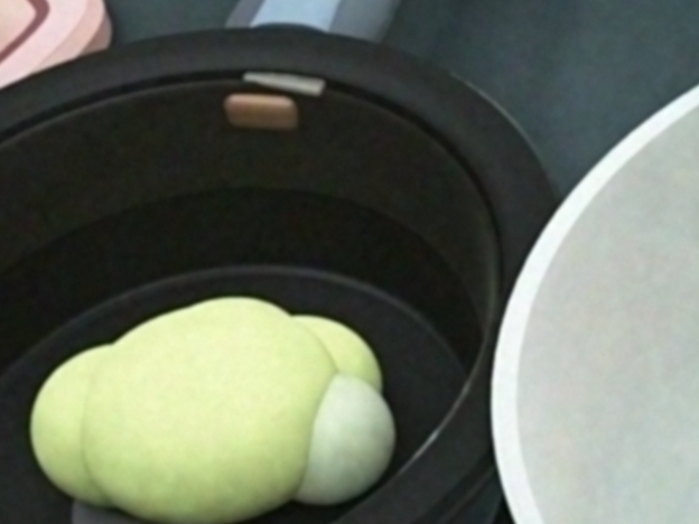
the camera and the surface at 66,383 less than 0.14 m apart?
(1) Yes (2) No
2
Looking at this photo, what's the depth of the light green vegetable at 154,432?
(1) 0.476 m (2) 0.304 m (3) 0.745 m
2
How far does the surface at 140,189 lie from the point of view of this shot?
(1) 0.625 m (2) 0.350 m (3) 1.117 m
2
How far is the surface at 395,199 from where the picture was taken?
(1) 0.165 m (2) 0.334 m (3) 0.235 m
2
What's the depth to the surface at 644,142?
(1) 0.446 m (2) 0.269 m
2
